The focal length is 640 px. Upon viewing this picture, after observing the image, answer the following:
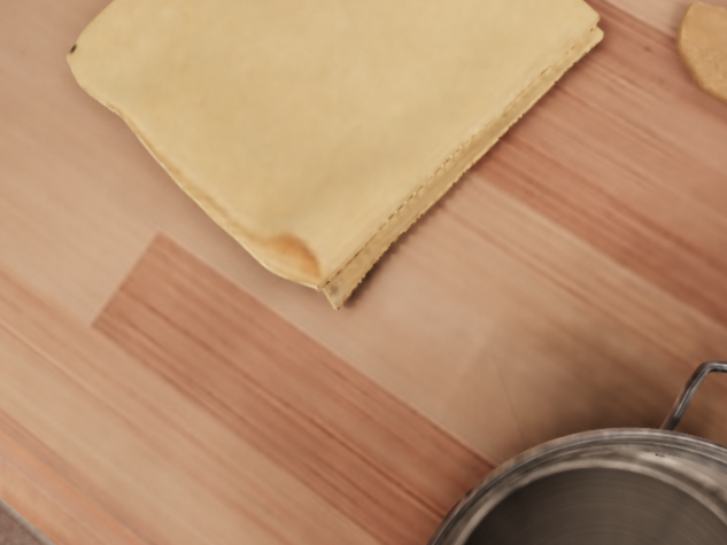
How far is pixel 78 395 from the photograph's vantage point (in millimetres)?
169

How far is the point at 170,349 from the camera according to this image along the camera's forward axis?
0.17 m

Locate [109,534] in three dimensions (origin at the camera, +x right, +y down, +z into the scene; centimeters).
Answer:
(-6.4, 6.6, 16.3)

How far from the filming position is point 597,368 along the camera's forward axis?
15.7 cm

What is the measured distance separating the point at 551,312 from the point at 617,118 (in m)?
0.06

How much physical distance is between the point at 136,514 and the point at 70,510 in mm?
17

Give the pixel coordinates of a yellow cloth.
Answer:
[407,55]

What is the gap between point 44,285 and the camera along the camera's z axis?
17.5cm

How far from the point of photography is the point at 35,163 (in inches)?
7.13

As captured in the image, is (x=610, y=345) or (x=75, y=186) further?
(x=75, y=186)

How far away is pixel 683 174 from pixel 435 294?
0.233 ft

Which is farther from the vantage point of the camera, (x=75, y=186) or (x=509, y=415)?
(x=75, y=186)

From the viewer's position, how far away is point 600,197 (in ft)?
0.54

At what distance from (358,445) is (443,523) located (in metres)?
0.04

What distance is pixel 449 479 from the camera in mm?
156

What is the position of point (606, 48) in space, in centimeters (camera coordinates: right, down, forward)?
(6.6, -6.0, 16.9)

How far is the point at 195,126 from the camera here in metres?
0.17
